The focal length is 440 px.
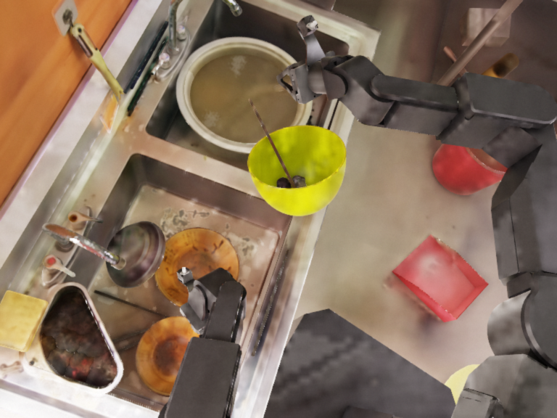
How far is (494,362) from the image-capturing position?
1.958 feet

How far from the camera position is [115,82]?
0.951m

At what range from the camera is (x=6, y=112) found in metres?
0.727

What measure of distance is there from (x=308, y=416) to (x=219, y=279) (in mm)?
754

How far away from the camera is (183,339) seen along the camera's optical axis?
105.4 cm

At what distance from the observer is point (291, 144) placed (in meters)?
1.038

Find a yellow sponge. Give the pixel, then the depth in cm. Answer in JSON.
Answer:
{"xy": [18, 336], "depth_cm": 82.7}

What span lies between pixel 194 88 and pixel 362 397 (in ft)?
3.539

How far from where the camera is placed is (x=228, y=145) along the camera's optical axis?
44.06 inches

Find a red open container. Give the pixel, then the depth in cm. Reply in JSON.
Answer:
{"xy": [423, 268], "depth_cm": 187.6}

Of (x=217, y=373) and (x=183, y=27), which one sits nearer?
(x=217, y=373)

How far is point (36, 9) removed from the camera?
706mm

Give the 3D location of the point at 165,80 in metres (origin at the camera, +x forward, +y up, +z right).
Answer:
(1.108, 0.324, -0.284)

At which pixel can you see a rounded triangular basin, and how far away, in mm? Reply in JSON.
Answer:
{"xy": [38, 361], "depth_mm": 839}

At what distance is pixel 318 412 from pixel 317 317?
0.290 meters

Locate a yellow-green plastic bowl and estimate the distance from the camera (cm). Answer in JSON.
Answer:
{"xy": [310, 161], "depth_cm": 105.3}

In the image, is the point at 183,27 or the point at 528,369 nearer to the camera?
the point at 528,369

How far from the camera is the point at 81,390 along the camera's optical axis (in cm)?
83.6

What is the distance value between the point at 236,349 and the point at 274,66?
86.1 cm

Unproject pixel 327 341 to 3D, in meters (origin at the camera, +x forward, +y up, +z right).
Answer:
(1.457, -0.438, 0.162)

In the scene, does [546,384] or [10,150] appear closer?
[546,384]
